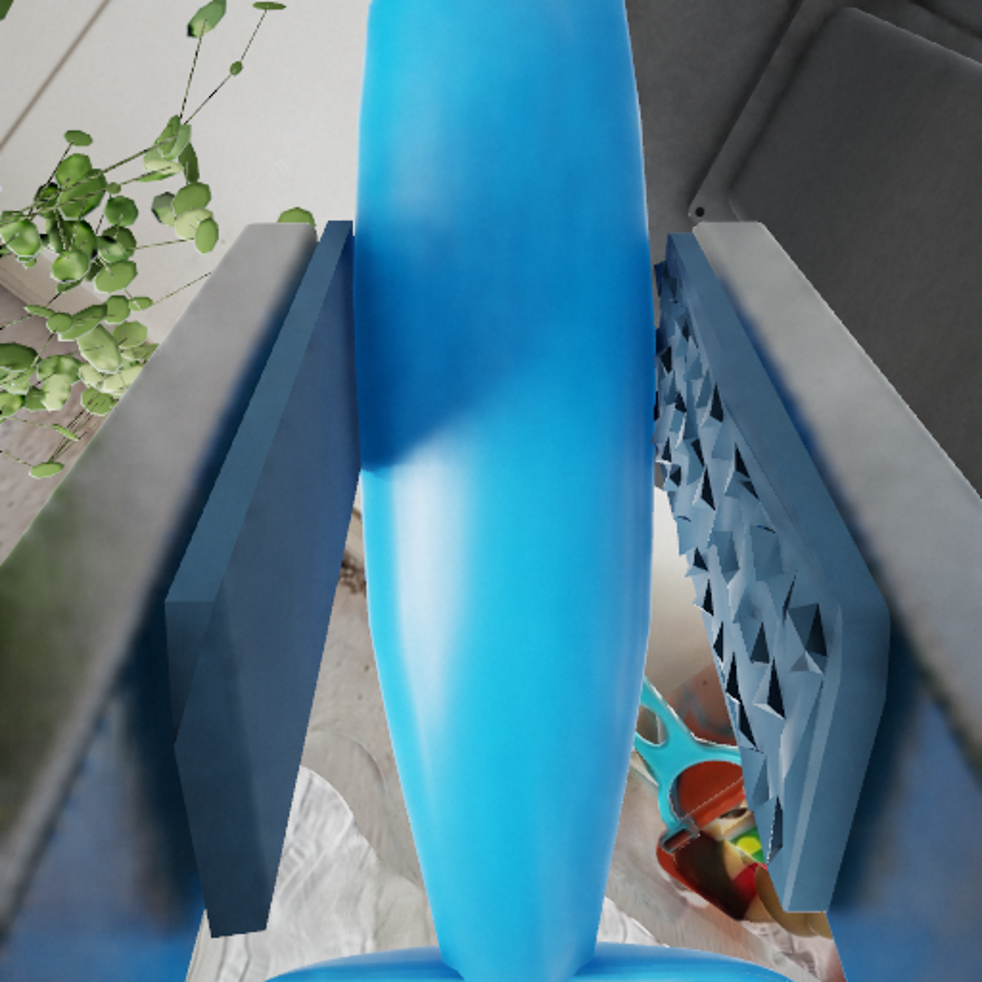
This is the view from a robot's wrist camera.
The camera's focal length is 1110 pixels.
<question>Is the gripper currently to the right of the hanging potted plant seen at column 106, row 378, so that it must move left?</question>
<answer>yes</answer>
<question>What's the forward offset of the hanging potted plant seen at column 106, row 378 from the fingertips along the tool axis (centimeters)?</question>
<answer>I'd say 17.7 centimeters.</answer>
